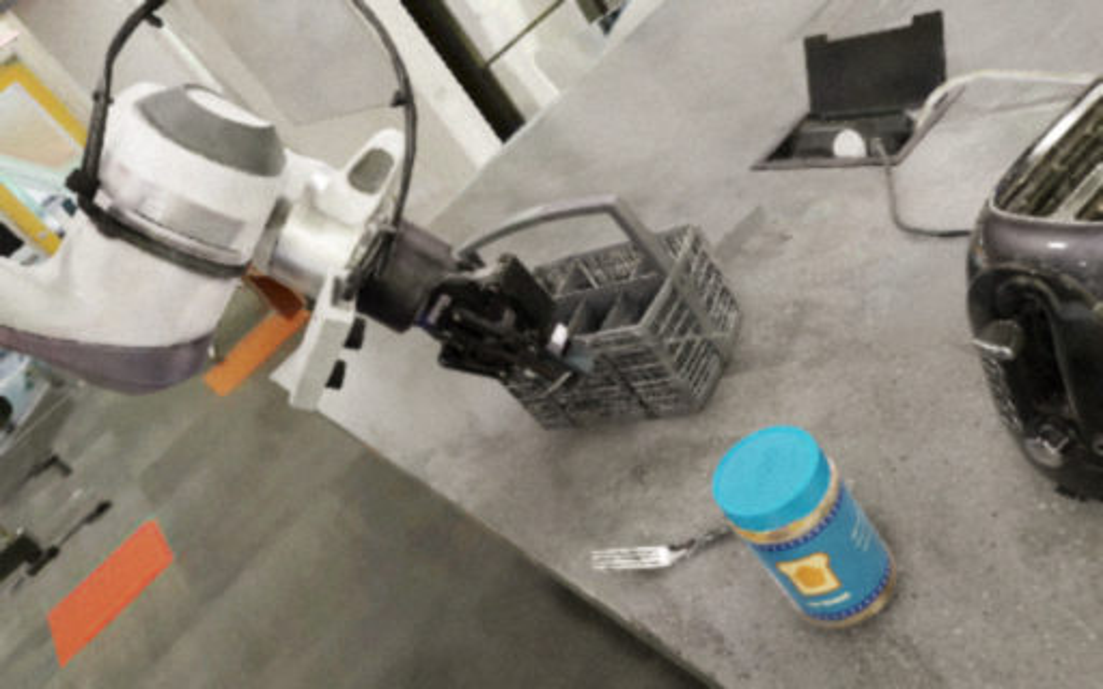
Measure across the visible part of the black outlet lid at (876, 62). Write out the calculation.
Actual size: about 8.7 cm
Opposite edges: (873, 32), (881, 107)
Apparent size = sqrt((881 - 873)^2 + (107 - 32)^2) = 75 px
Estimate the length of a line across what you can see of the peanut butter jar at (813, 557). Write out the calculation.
Actual size: about 7.1 cm
Opposite edges: (775, 582), (869, 521)
Apparent size = sqrt((869 - 775)^2 + (582 - 521)^2) = 112 px
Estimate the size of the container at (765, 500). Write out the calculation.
Actual size: about 7.0 cm
Opposite edges: (724, 511), (819, 447)
Apparent size = sqrt((819 - 724)^2 + (511 - 447)^2) = 115 px
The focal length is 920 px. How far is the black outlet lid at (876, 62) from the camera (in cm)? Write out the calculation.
Depth = focal length * actual size / apparent size = 920 * 8.7 / 75 = 106.7 cm
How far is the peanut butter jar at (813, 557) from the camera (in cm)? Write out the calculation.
Depth = focal length * actual size / apparent size = 920 * 7.1 / 112 = 58.3 cm
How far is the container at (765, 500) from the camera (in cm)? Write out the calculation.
Depth = focal length * actual size / apparent size = 920 * 7.0 / 115 = 56.0 cm
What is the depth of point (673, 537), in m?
0.757
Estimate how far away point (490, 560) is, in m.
2.537
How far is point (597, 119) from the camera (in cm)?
166.4
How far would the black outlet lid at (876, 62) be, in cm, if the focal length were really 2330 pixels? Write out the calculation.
Depth = focal length * actual size / apparent size = 2330 * 8.7 / 75 = 270.3 cm
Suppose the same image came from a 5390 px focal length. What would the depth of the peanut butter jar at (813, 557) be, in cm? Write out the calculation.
Depth = focal length * actual size / apparent size = 5390 * 7.1 / 112 = 341.7 cm
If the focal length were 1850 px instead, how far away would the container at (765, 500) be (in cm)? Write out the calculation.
Depth = focal length * actual size / apparent size = 1850 * 7.0 / 115 = 112.6 cm
